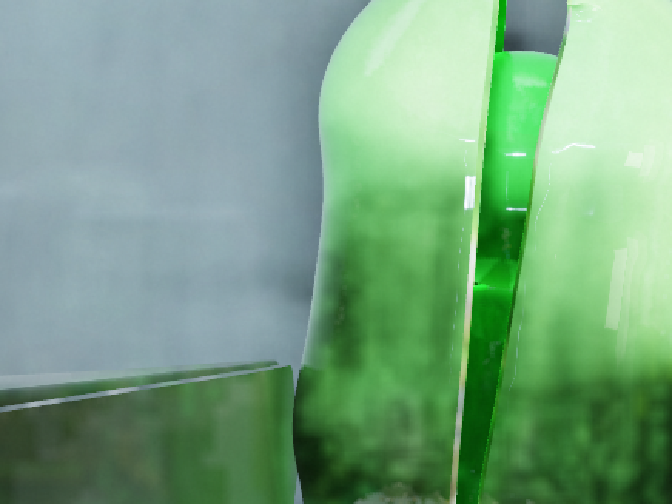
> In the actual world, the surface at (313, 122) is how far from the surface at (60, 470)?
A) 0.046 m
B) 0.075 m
B
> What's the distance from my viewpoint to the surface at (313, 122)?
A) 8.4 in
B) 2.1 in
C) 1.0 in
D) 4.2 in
D
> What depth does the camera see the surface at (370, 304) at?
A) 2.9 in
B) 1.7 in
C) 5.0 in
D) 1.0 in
A
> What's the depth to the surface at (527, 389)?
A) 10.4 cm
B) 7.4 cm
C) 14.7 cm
B
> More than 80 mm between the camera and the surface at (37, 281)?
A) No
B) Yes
B
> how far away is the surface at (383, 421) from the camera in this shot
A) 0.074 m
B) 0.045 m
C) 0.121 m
A
